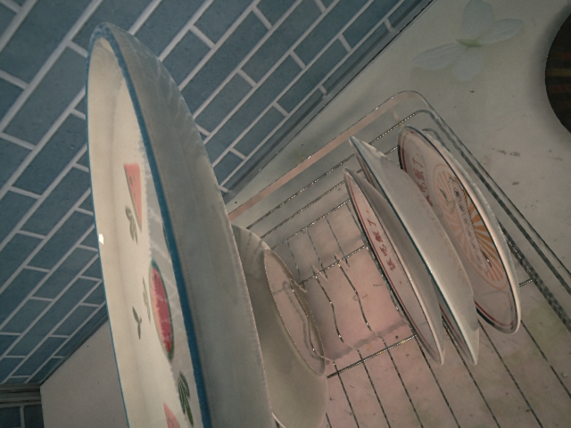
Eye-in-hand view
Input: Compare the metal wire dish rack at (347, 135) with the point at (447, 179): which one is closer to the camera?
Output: point at (447, 179)
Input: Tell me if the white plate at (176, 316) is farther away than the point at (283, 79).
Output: No
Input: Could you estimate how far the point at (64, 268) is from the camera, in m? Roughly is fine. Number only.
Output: 0.60
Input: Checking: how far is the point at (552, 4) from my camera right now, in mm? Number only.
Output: 437
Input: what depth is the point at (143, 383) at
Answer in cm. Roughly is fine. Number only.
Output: 22
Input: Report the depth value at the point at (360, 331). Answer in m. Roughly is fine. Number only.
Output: 0.44
